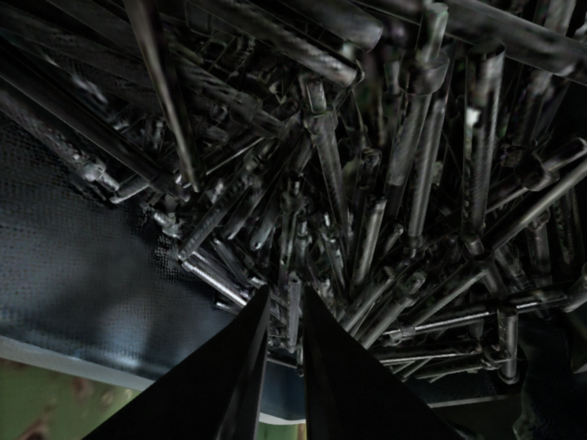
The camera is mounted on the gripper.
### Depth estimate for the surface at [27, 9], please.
The camera sees the surface at [27, 9] at a depth of 85 mm.

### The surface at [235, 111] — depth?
The distance between the lens and the surface at [235, 111] is 74 mm.

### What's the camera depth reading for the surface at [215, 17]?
The surface at [215, 17] lies at roughly 74 mm from the camera.

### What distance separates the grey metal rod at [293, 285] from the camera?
Seen from the camera, the grey metal rod at [293, 285] lies at a depth of 124 mm.

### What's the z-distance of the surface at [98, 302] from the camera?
The surface at [98, 302] is at a depth of 98 mm.

